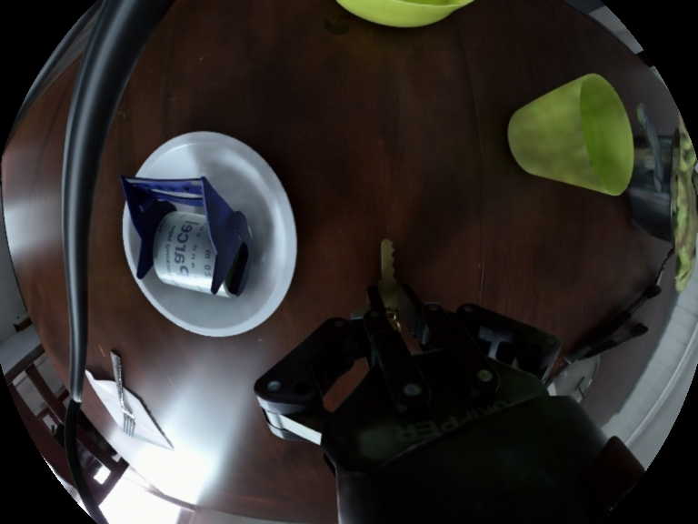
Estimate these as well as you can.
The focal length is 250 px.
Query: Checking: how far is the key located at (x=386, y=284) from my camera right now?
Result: 0.165 metres
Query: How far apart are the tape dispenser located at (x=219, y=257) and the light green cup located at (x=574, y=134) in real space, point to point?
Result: 0.198 metres
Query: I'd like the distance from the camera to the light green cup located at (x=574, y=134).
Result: 0.081 metres
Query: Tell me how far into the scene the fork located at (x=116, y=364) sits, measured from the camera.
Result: 0.202 metres
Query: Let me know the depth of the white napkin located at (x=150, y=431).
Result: 0.251 metres
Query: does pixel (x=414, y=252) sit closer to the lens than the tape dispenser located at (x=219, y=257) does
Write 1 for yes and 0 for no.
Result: 0
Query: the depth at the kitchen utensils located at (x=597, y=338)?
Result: 0.210 metres
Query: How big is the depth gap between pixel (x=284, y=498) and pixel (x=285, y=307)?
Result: 0.127 metres
